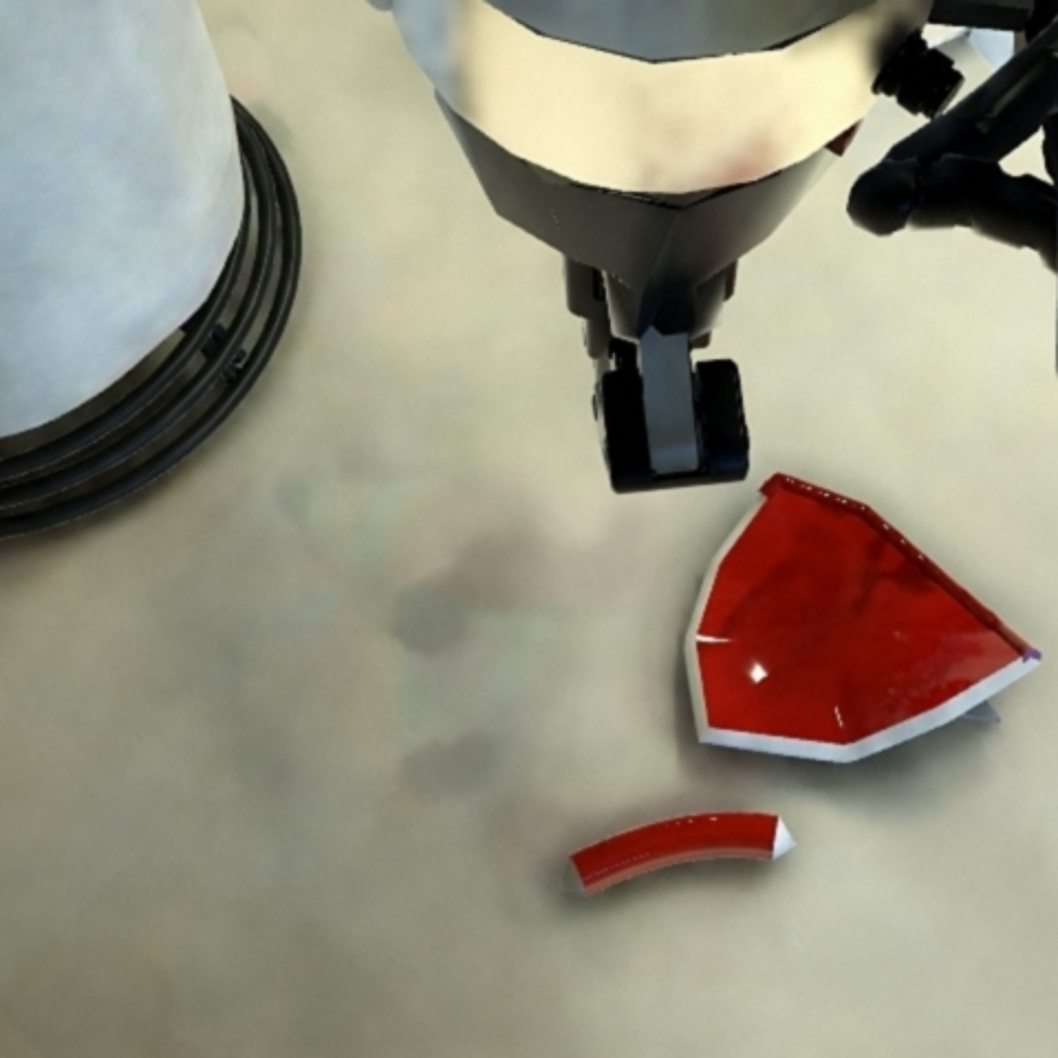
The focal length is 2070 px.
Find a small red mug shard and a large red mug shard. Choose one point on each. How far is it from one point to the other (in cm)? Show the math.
Small red mug shard: pixel (770, 845), depth ~ 49.5 cm
Large red mug shard: pixel (884, 644), depth ~ 52.4 cm
Offset across the image ~ 5.5 cm
Depth offset = 52.4 - 49.5 = 2.9 cm
Straight-line distance = sqrt(offset across the image**2 + depth offset**2) = sqrt(5.5**2 + 2.9**2) = 6.2 cm
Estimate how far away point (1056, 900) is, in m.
0.501
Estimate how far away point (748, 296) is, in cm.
58.2
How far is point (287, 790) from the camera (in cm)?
51.6
